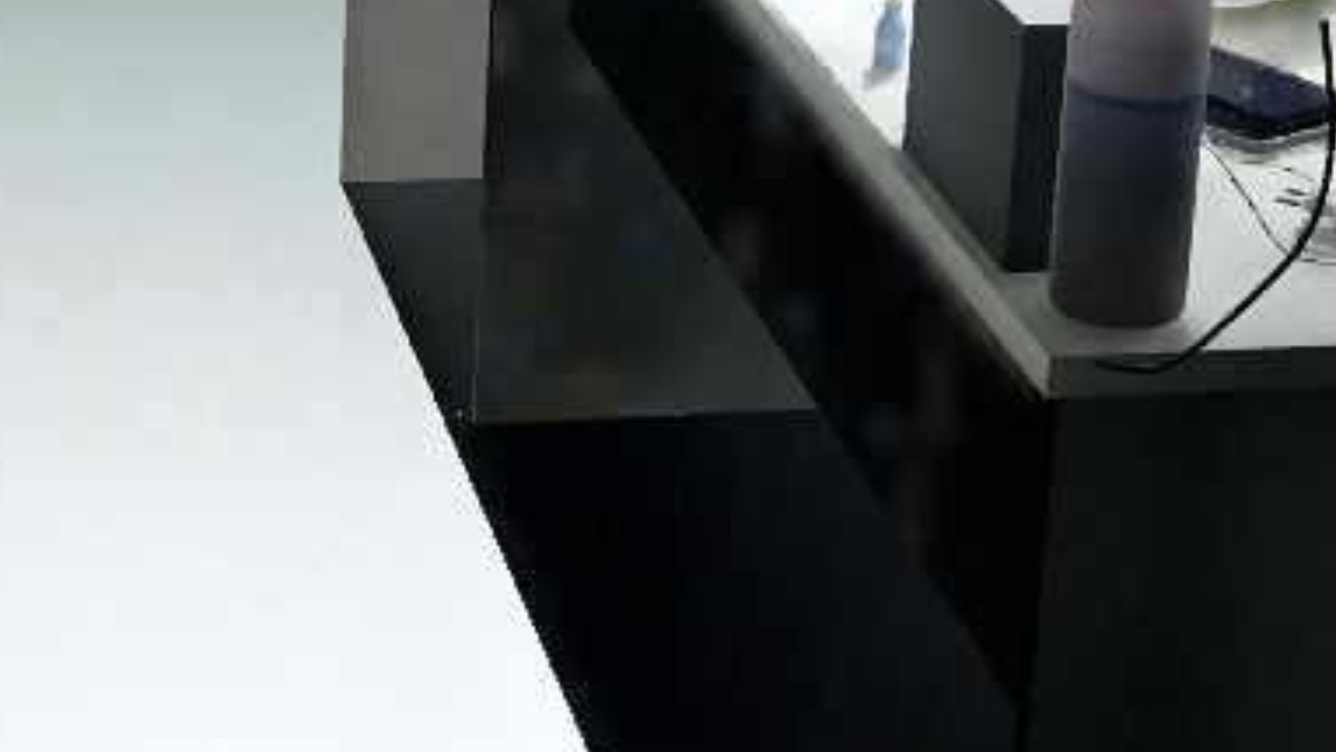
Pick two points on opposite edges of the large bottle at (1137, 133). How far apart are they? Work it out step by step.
Physical span: about 7.9 cm
Edges: (1060, 126), (1203, 139)
Span in pixels = sqrt((1203 - 1060)^2 + (139 - 126)^2) = 144 px
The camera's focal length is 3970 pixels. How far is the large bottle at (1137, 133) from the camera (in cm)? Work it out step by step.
Depth = focal length * physical span / span in pixels = 3970 * 7.9 / 144 = 217.8 cm
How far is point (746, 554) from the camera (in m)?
3.660
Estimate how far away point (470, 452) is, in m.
3.835
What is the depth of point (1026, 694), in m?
2.269
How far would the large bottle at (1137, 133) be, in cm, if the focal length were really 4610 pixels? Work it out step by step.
Depth = focal length * physical span / span in pixels = 4610 * 7.9 / 144 = 252.9 cm
